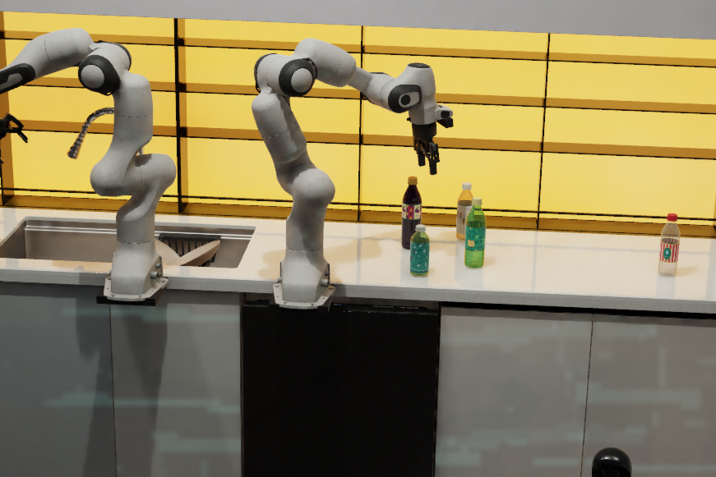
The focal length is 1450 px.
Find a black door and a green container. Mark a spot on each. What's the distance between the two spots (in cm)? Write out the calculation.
Black door: at (355, 377), depth ≈ 442.9 cm
Green container: at (420, 250), depth ≈ 438.4 cm
Offset across the image ≈ 43.4 cm
Depth offset = 442.9 - 438.4 = 4.5 cm
Total distance = √(offset across the image² + depth offset²) = √(43.4² + 4.5²) = 43.6 cm
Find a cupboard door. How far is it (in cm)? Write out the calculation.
Position in the image: (494, 401)
Edges: (437, 404), (585, 412)
Span in the image = √((585 - 437)² + (412 - 404)²) = 148 px
Real span ≈ 45.3 cm
Depth = focal length × real span / span in the image = 1450 × 45.3 / 148 = 443.8 cm
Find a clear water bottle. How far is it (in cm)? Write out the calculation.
Position in the image: (668, 245)
Edges: (666, 276), (672, 213)
Span in the image = √((672 - 666)² + (276 - 213)²) = 63 px
Real span ≈ 19.9 cm
Depth = focal length × real span / span in the image = 1450 × 19.9 / 63 = 458.0 cm
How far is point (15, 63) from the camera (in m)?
4.064
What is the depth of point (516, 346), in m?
4.394
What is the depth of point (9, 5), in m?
4.414
